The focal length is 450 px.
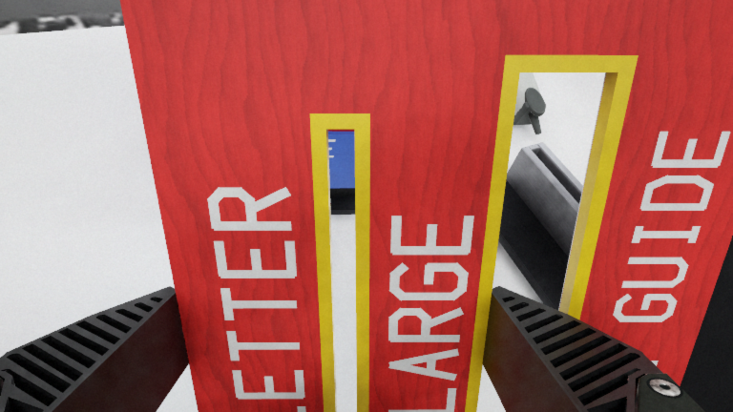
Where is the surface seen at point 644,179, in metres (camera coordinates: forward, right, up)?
(0.120, 0.074, 0.007)

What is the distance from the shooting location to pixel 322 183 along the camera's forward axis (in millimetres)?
120

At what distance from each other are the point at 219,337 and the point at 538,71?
11.8cm

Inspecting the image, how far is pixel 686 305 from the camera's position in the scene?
0.446ft

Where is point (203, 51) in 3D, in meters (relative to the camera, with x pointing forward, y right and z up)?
(0.107, -0.039, 0.037)

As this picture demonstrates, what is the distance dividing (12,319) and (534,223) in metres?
0.394

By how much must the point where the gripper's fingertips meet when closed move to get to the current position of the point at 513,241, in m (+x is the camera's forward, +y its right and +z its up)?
(0.215, 0.133, 0.002)

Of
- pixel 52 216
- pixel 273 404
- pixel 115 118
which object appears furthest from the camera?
pixel 115 118

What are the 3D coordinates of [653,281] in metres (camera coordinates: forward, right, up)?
(0.133, 0.085, -0.022)

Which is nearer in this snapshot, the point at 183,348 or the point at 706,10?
the point at 706,10

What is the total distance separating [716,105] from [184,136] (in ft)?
0.442

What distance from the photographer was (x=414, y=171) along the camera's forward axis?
119mm

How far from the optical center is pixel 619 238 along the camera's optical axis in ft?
0.417

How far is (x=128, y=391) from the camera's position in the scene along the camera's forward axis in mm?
109

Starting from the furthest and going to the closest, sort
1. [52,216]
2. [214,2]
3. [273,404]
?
[52,216] → [273,404] → [214,2]

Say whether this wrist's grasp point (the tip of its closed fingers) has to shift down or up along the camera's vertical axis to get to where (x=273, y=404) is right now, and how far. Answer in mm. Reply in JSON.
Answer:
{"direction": "down", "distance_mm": 35}

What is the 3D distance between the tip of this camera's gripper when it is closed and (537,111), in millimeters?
362

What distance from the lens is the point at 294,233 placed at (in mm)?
126

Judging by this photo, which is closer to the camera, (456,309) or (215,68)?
(215,68)

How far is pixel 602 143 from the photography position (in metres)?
0.117

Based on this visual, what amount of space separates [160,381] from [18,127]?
381 mm

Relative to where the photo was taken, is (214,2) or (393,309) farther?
(393,309)

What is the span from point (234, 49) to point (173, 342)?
86 millimetres

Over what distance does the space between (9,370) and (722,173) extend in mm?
179

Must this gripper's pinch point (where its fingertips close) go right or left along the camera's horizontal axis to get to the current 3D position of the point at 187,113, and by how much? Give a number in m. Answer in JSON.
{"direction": "left", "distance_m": 0.035}

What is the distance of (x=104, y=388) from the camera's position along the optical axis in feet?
0.325

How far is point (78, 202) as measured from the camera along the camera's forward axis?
354 mm
